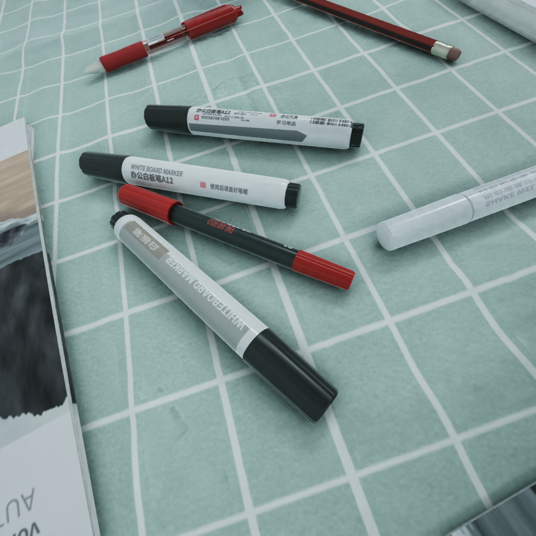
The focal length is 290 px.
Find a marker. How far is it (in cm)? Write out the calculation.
Position in the image: (198, 289)
Opposite edges: (173, 291), (197, 266)
Apparent size = sqrt((197 - 173)^2 + (291 - 266)^2) = 35 px
Physical size ≈ 1.6 cm
Distance from the camera = focal length * physical size / apparent size = 290 * 1.6 / 35 = 13.3 cm
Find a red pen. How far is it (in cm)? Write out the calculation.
Position in the image: (111, 60)
Opposite edges: (83, 72), (188, 31)
Apparent size = sqrt((188 - 83)^2 + (72 - 31)^2) = 113 px
Physical size ≈ 9.4 cm
Distance from the camera = focal length * physical size / apparent size = 290 * 9.4 / 113 = 24.1 cm
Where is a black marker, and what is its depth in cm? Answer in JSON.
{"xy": [205, 227], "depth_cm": 15.2}
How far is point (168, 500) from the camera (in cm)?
11.0
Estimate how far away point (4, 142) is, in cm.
21.3
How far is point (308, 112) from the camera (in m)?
0.197
